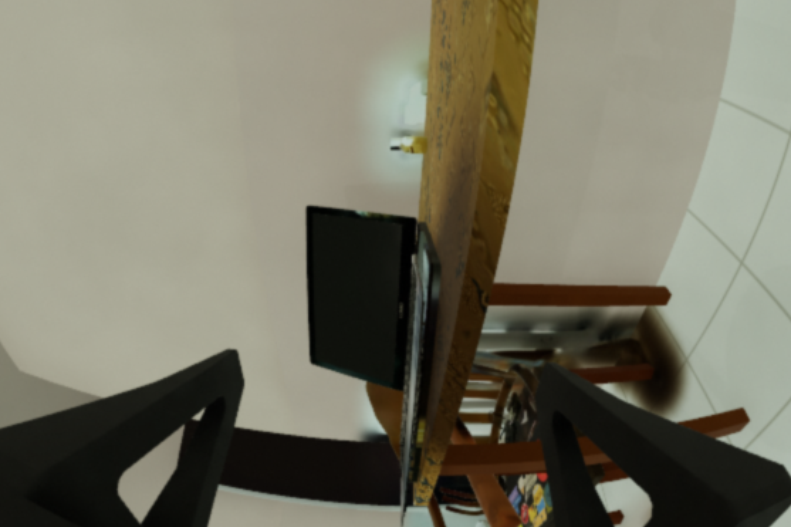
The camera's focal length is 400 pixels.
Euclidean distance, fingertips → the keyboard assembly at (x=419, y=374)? 35.2 centimetres
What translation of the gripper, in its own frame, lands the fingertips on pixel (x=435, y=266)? 4.6 centimetres to the right, 12.4 centimetres down, 33.3 centimetres forward
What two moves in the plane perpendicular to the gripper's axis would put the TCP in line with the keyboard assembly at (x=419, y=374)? 3.0 centimetres to the right, 22.9 centimetres down
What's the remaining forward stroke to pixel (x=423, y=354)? 31.3 centimetres
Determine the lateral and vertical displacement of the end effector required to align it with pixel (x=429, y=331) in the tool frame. 4.3 centimetres to the right, 20.5 centimetres down
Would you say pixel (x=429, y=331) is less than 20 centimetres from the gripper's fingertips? No
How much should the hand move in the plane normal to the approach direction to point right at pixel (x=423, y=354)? 3.8 centimetres to the right, 23.8 centimetres down
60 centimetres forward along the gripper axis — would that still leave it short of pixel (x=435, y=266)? No
